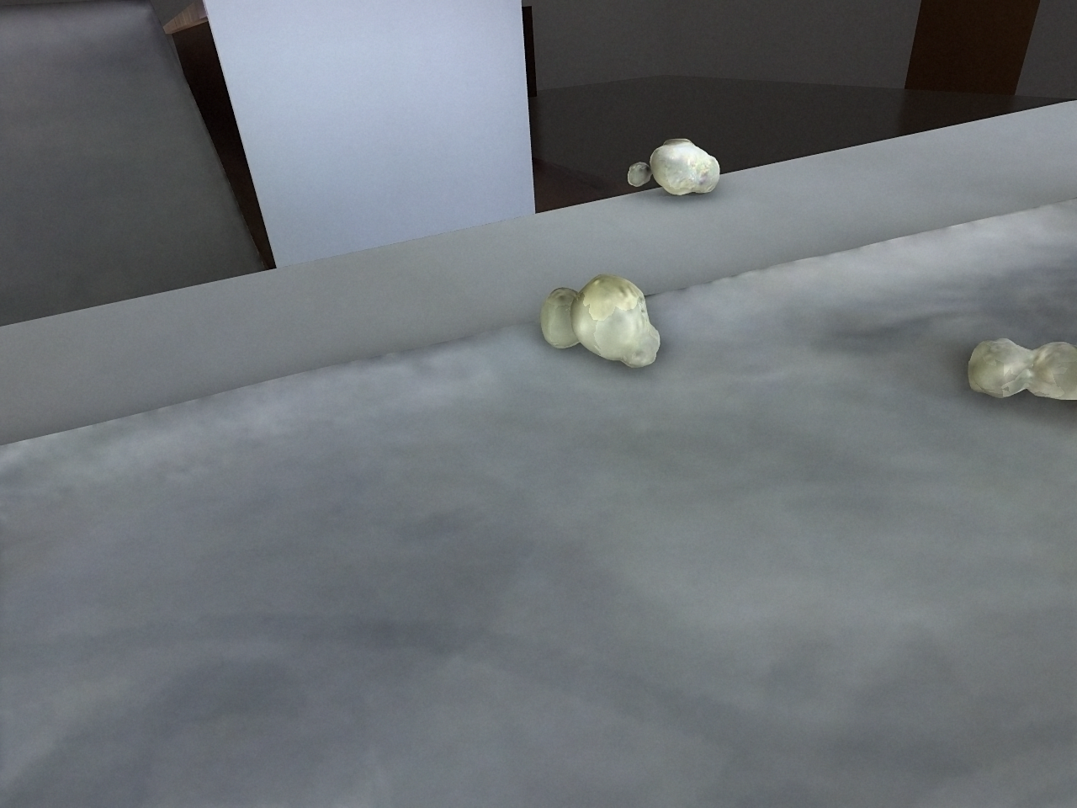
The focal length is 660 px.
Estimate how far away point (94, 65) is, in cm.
53.7
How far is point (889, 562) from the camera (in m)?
0.069
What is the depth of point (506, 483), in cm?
8.5
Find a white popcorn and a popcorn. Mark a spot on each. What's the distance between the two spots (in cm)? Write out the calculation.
White popcorn: at (681, 177), depth ≈ 19.9 cm
Popcorn: at (590, 317), depth ≈ 10.0 cm
Gap in the image plane ≈ 6.5 cm
Depth gap = 19.9 - 10.0 = 9.9 cm
Total distance = sqrt(gap in the image plane^2 + depth gap^2) = sqrt(6.5^2 + 9.9^2) = 11.8 cm
